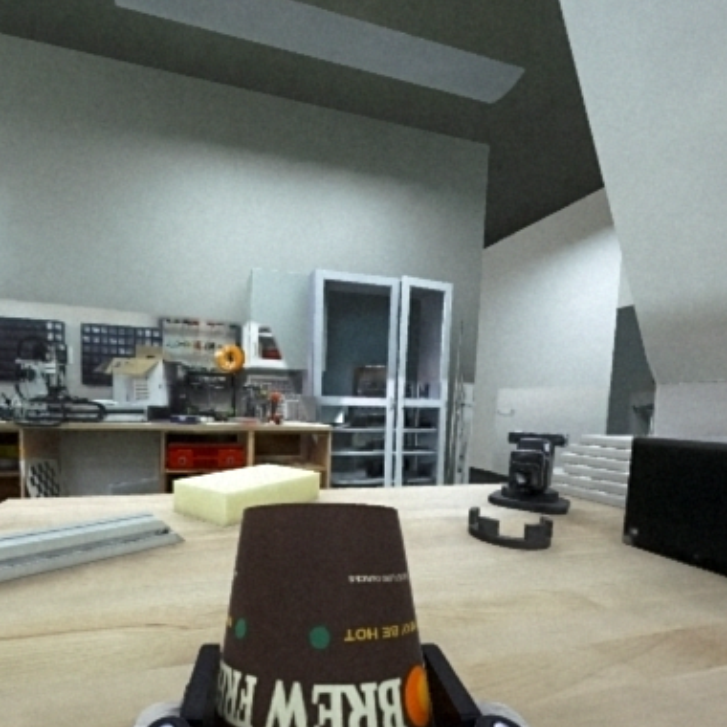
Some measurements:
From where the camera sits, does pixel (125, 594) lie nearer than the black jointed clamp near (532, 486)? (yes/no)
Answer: Yes
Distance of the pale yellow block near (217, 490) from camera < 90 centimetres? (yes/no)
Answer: Yes
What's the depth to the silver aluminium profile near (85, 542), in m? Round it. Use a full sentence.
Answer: From where the picture was taken, the silver aluminium profile near (85, 542) is about 0.34 metres away.
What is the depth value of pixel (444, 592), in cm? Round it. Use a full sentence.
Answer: From the viewpoint of this photo, pixel (444, 592) is 38 centimetres away.
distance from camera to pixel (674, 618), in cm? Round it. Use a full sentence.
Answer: The estimated depth of pixel (674, 618) from the camera is 38 centimetres.
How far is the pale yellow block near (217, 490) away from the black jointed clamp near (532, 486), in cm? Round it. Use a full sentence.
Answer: In the real scene, the pale yellow block near (217, 490) and the black jointed clamp near (532, 486) are separated by 55 centimetres, point to point.
